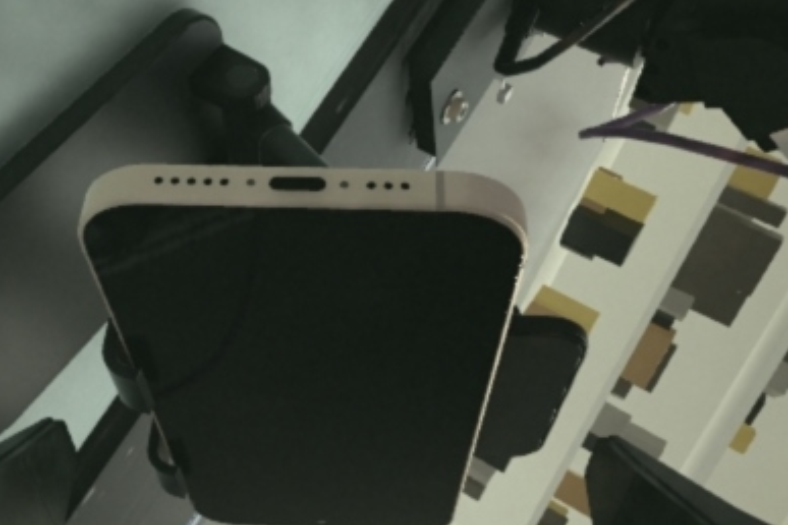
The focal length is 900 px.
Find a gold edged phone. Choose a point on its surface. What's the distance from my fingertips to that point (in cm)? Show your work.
Where the fingertips would meet: at (323, 424), depth ≈ 14.3 cm
Gold edged phone: at (341, 410), depth ≈ 18.9 cm
Ahead = object depth − fingertip depth = 18.9 − 14.3 = 4.6 cm
Right of the fingertips ≈ 0.4 cm
Down from the fingertips ≈ 0.4 cm
Distance = √(ahead² + right² + down²) = √(4.6² + 0.4² + 0.4²) = 4.6 cm
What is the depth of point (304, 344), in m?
0.167
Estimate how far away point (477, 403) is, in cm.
18.3
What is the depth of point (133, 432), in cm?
31.3
